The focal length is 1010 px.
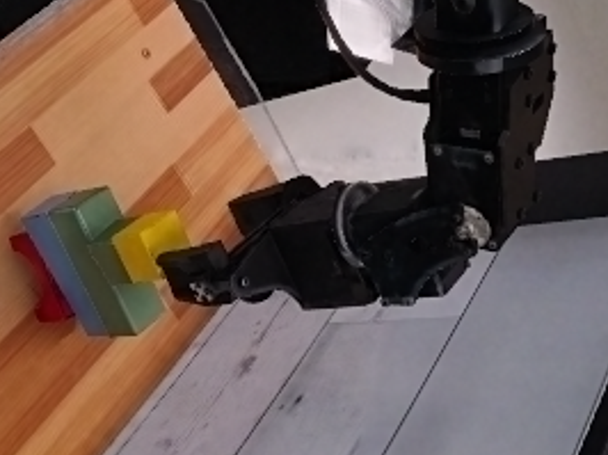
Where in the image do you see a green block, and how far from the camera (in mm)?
(94, 202), 588 mm

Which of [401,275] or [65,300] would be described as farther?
[65,300]

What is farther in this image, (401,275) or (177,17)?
(177,17)

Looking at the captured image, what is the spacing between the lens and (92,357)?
68.2 centimetres

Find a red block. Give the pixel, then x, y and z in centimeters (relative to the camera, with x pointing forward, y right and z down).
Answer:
[56,298], at (63.1, -15.5, 4.4)

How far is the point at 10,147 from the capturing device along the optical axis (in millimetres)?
651

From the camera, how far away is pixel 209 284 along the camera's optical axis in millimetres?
480

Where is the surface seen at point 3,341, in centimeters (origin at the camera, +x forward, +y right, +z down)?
(63.2, -18.9, 7.2)

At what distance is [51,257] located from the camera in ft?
2.026

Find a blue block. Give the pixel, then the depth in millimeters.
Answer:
[42, 238], 612 millimeters

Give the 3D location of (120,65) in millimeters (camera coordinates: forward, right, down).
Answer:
(727, -132, -116)

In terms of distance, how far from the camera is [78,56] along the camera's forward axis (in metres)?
0.701

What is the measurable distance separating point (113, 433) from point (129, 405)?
0.075 ft

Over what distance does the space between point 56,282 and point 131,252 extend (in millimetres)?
102

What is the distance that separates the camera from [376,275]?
1.491ft

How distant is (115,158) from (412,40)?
0.371m

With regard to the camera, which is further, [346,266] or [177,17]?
[177,17]

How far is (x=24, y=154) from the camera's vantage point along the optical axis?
65.9cm

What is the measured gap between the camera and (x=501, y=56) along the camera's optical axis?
37.1cm

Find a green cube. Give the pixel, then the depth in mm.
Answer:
(106,261), 577 mm

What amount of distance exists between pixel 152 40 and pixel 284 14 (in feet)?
0.865
